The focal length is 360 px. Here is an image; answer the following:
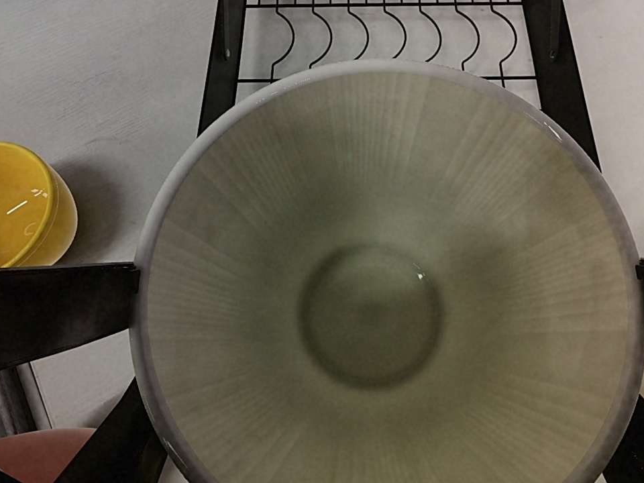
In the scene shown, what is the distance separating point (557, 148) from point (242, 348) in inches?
3.37

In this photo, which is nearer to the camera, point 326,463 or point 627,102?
point 326,463

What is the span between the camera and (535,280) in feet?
0.266

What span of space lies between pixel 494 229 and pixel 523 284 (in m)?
0.017

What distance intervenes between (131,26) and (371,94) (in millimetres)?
431

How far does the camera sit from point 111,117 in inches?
14.40

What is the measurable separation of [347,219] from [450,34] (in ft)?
1.087

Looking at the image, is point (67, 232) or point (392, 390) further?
point (67, 232)

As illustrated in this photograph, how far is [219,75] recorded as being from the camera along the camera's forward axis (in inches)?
11.67

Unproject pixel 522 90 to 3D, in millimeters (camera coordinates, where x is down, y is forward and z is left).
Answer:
(-149, 334, -199)

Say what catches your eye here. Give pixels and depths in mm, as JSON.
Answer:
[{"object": "green mug", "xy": [345, 208], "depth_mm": 128}]

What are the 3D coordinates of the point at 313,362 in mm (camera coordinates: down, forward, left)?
(47, 141, 3)

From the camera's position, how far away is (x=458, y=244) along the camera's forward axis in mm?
118

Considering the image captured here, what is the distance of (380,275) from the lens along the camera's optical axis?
151 millimetres

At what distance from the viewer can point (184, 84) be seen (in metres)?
0.370

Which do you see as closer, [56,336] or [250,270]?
[56,336]

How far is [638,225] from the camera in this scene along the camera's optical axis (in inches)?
11.24

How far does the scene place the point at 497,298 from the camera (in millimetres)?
102
